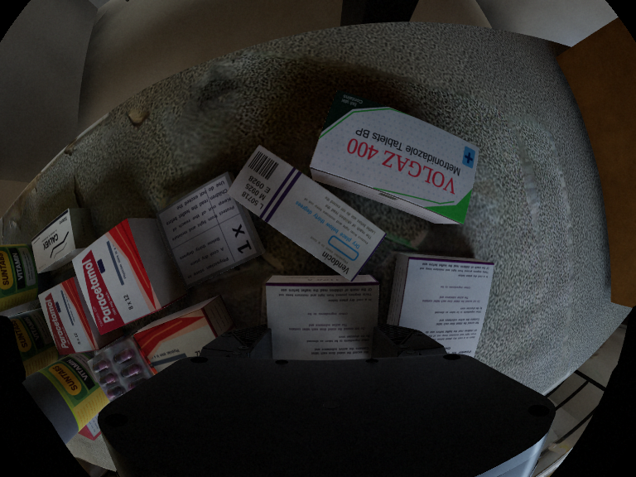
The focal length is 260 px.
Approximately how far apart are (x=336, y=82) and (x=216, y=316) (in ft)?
0.685

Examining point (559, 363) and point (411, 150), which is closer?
point (411, 150)

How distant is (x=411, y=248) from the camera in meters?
0.195

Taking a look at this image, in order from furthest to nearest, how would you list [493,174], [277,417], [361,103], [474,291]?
[493,174] > [474,291] > [361,103] > [277,417]

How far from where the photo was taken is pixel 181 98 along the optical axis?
188mm

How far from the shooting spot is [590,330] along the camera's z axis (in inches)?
7.87

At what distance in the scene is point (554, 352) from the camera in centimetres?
20.1

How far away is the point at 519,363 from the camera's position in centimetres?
20.1

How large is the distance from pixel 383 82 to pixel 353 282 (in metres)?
0.167

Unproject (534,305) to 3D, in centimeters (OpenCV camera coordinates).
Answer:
(22.8, 7.1, 19.7)

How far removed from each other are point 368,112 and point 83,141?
30.2 centimetres

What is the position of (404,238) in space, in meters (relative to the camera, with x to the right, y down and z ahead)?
(0.068, 0.000, 0.194)

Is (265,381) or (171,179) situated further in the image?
(171,179)

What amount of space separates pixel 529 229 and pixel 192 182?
0.314 metres

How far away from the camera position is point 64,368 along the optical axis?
0.153 meters

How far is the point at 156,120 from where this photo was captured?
0.189 metres

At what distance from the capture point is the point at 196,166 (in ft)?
0.630
